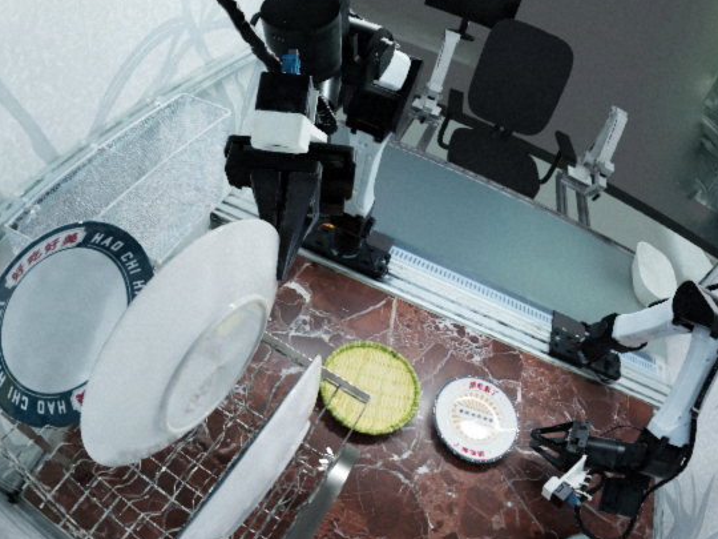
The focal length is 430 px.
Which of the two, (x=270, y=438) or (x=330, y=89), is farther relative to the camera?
(x=330, y=89)

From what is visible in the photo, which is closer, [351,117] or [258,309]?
[258,309]

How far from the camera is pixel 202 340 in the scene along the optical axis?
227 mm

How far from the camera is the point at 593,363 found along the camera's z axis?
0.859 m

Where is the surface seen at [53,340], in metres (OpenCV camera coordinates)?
(-0.274, 0.064, 0.319)

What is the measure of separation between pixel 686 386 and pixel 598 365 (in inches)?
15.21

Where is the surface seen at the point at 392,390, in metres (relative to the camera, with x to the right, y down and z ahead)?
(0.061, 0.217, 0.755)

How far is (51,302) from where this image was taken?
308 mm

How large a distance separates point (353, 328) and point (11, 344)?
628 mm

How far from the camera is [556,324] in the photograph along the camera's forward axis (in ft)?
3.109

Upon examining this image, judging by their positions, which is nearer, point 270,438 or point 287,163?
point 270,438

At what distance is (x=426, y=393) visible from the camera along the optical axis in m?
0.773

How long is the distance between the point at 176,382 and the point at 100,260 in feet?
0.648

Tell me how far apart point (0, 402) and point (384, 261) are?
2.523 ft

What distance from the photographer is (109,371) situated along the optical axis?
0.183 meters

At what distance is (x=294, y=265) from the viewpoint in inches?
35.77

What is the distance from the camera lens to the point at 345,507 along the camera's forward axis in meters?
0.604
